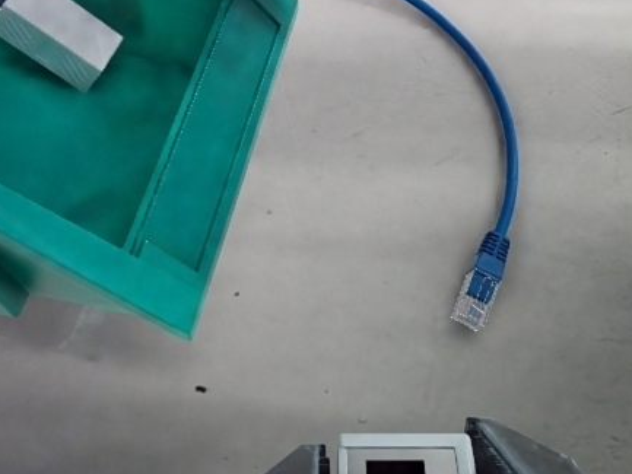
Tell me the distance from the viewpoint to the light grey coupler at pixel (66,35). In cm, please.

around 22.3cm

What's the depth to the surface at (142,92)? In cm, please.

around 24.4cm

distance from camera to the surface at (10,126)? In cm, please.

around 23.6cm

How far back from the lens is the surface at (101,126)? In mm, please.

around 236mm

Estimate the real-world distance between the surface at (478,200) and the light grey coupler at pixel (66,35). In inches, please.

around 7.0in

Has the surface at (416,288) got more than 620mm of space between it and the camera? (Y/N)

N

